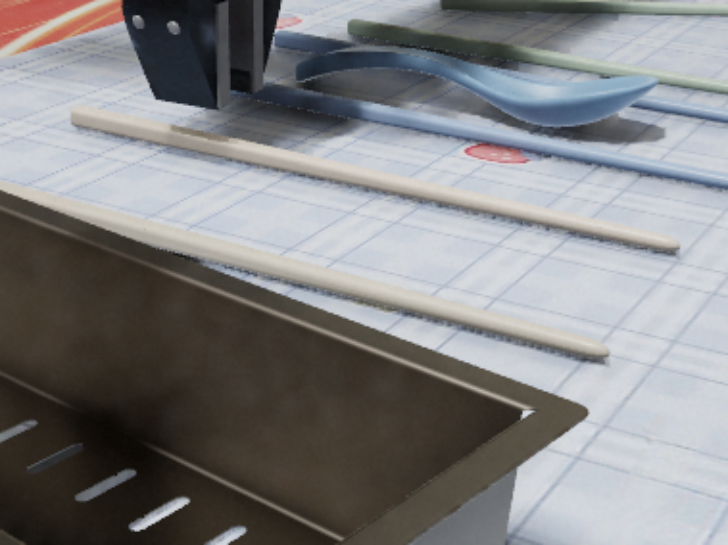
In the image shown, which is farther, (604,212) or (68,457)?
(604,212)

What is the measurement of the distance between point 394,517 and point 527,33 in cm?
48.8

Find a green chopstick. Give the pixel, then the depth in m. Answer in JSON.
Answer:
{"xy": [356, 27], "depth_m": 0.658}

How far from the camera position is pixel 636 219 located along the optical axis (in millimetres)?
454

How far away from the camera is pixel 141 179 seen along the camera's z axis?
0.479 meters

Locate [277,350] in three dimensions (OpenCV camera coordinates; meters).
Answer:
(-0.017, 0.016, 0.287)

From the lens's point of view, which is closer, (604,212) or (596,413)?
(596,413)

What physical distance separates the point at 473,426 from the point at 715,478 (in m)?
0.078

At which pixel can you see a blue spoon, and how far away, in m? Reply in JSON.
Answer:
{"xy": [573, 100], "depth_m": 0.514}

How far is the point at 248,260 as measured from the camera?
15.90 inches

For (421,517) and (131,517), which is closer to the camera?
(421,517)

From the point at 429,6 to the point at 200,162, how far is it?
0.263 metres

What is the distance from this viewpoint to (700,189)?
1.581 feet

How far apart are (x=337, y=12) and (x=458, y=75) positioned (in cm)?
17.7

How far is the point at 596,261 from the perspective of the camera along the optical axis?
0.421 metres

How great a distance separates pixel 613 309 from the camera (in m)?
0.390

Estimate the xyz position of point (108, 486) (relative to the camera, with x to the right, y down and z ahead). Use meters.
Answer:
(-0.054, 0.045, 0.304)

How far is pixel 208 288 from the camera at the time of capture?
11.68 inches

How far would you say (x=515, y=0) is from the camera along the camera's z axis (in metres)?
0.711

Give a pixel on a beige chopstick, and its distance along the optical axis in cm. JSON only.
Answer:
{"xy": [131, 223], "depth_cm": 42.3}
